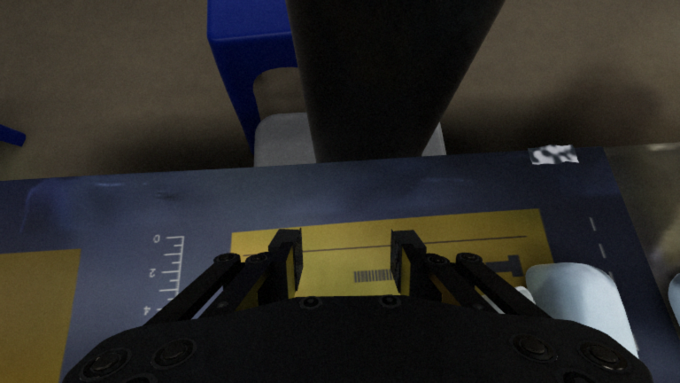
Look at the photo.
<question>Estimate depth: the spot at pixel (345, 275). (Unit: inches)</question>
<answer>~6.8 inches.</answer>
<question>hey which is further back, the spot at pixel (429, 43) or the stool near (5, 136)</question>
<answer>The stool near (5, 136).</answer>
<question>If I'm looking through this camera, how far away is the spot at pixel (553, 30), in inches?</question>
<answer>~47.6 inches.</answer>
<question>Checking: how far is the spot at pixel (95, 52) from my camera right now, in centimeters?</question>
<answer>~118.9 centimeters.</answer>
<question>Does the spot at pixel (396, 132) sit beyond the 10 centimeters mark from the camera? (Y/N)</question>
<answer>Y.</answer>
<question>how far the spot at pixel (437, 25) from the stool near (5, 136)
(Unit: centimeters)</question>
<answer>~144.8 centimeters.</answer>
